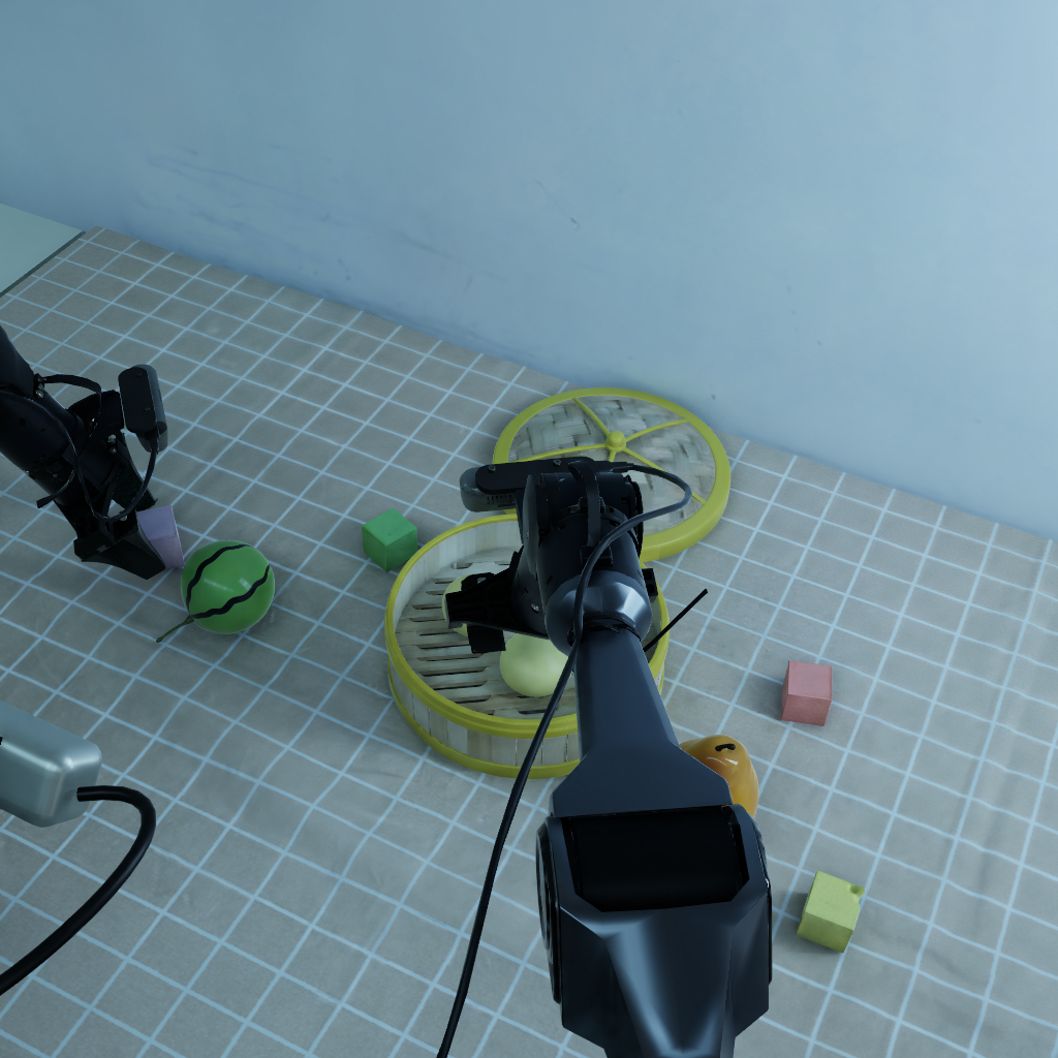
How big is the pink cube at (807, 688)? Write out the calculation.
Physical span ~ 4.7 cm
Endpoints: (802, 723), (811, 663)
Span in pixels = sqrt((811 - 802)**2 + (723 - 663)**2) = 61 px
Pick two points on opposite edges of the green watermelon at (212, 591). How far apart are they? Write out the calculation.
Physical span ~ 7.2 cm
Endpoints: (207, 543), (218, 633)
Span in pixels = sqrt((218 - 207)**2 + (633 - 543)**2) = 91 px
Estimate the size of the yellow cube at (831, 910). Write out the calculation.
Physical span ~ 4.6 cm
Endpoints: (819, 943), (843, 880)
Span in pixels = sqrt((843 - 819)**2 + (943 - 880)**2) = 67 px
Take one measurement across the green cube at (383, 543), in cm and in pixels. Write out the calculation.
Physical span ~ 4.7 cm
Endpoints: (370, 557), (407, 520)
Span in pixels = sqrt((407 - 370)**2 + (557 - 520)**2) = 52 px
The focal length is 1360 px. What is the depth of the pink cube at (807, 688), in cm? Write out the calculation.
Distance = focal length * physical span / span in pixels = 1360 * 4.7 / 61 = 104.8 cm
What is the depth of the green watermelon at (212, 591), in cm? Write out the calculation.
Distance = focal length * physical span / span in pixels = 1360 * 7.2 / 91 = 107.6 cm
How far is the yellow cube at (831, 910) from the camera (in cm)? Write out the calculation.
Distance = focal length * physical span / span in pixels = 1360 * 4.6 / 67 = 93.4 cm
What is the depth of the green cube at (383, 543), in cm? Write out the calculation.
Distance = focal length * physical span / span in pixels = 1360 * 4.7 / 52 = 122.9 cm
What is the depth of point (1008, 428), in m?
1.168
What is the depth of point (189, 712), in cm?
105.7
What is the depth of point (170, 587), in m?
1.153
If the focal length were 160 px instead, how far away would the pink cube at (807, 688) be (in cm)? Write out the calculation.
Distance = focal length * physical span / span in pixels = 160 * 4.7 / 61 = 12.3 cm
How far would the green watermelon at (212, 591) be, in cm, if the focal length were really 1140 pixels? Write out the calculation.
Distance = focal length * physical span / span in pixels = 1140 * 7.2 / 91 = 90.2 cm
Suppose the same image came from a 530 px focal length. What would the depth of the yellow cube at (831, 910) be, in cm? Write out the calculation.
Distance = focal length * physical span / span in pixels = 530 * 4.6 / 67 = 36.4 cm
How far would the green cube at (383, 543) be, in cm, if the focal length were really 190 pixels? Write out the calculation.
Distance = focal length * physical span / span in pixels = 190 * 4.7 / 52 = 17.2 cm
